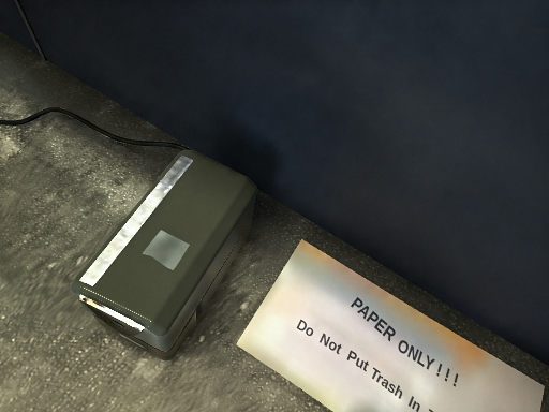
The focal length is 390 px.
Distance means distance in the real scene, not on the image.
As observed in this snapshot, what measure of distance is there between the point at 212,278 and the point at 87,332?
12.5cm

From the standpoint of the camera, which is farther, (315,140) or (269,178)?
(269,178)

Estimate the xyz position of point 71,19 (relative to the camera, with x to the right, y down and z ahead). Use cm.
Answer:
(-21.4, -19.6, 40.5)

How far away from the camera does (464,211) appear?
29.7 centimetres

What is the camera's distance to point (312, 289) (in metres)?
0.39

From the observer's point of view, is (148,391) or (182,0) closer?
(182,0)

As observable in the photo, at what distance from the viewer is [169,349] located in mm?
316

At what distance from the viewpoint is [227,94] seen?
35.2cm

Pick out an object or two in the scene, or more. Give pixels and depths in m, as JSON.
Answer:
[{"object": "paper sign", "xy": [434, 370], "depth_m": 0.364}, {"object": "electric pencil sharpener", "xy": [157, 290], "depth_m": 0.274}, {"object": "black power cord", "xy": [29, 118], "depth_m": 0.435}]

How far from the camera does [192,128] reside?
428 mm

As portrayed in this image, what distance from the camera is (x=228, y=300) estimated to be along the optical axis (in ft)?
1.23

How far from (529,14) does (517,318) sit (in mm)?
278

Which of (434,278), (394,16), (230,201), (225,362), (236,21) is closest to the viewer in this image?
(394,16)

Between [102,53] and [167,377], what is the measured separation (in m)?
0.34

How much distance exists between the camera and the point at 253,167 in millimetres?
418

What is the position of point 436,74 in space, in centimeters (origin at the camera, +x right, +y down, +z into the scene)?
(9.7, -7.9, 23.1)

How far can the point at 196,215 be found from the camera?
310 millimetres

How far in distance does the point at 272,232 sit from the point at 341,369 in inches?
5.98
